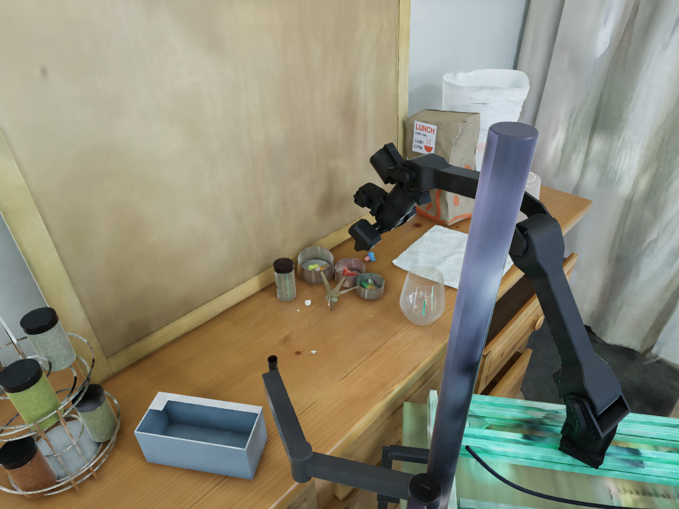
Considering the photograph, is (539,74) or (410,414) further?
(539,74)

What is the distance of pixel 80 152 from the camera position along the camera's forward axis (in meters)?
0.672

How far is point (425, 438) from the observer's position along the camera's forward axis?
2.743 ft

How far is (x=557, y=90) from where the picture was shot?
172.2 cm

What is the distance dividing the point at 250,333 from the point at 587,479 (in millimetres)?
650

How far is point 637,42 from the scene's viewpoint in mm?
1516

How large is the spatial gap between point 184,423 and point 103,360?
196mm

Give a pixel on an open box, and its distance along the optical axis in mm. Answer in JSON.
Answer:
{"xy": [219, 441], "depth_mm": 722}

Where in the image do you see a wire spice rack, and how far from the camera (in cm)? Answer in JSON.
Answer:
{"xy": [69, 462], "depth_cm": 69.4}

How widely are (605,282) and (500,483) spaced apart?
4.924 feet

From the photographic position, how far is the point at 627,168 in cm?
172.6

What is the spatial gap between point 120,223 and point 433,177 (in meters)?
0.539

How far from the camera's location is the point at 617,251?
6.125 ft

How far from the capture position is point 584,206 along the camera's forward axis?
1.324 meters

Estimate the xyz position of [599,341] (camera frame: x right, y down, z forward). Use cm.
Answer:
(117.2, 39.4, 207.8)

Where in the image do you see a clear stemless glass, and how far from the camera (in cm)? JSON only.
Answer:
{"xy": [420, 291], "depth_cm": 86.9}

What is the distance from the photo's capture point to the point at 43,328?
2.036 ft

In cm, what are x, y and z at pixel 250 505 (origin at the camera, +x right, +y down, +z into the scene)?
(-12.4, 35.1, 64.4)

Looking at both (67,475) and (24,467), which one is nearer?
(24,467)

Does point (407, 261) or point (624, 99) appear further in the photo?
point (624, 99)

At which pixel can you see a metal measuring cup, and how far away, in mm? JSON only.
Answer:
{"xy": [340, 265], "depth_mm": 1075}
